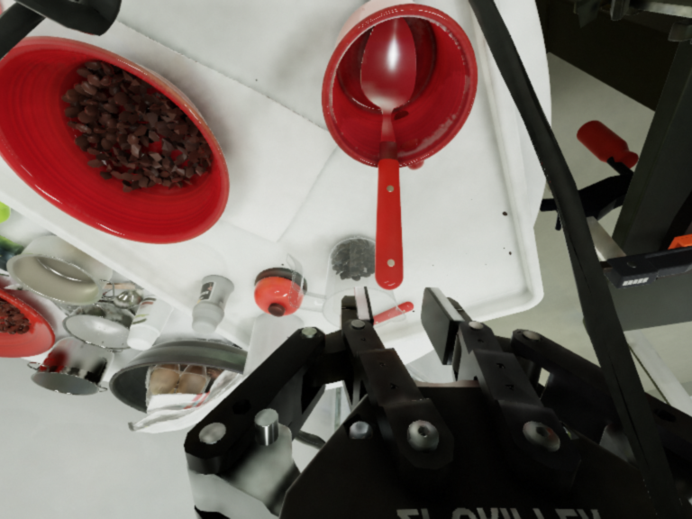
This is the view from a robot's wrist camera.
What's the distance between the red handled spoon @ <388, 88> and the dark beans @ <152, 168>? About 22.1 cm apart.
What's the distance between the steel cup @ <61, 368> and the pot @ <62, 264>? About 20.3 cm apart.
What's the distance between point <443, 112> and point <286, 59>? About 12.7 cm apart.
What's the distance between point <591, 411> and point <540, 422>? About 4.0 cm apart.
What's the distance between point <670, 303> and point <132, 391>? About 87.1 cm apart.
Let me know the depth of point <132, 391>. Approximately 62.1 cm.
